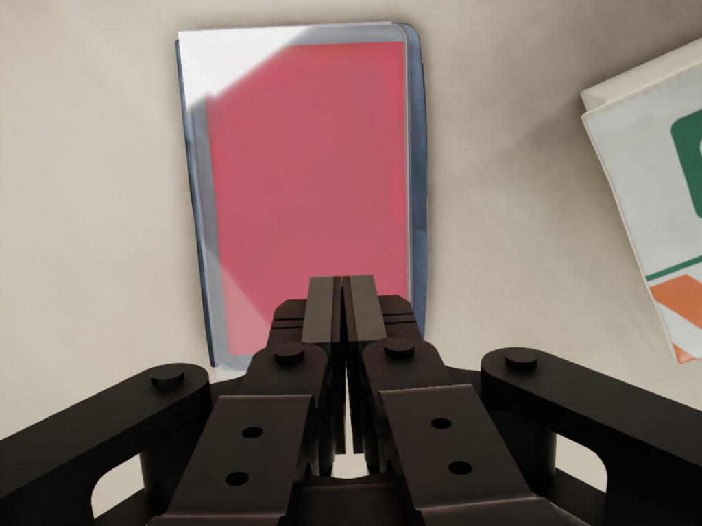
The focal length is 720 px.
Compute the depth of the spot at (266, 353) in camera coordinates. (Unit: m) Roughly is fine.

0.12m.

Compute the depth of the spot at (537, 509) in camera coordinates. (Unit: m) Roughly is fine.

0.07m.

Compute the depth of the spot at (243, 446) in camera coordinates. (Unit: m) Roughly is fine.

0.08m.

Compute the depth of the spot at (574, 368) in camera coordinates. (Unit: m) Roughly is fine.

0.11m.

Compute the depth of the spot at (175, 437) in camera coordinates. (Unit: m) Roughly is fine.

0.11m.

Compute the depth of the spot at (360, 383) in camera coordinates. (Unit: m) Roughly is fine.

0.12m.

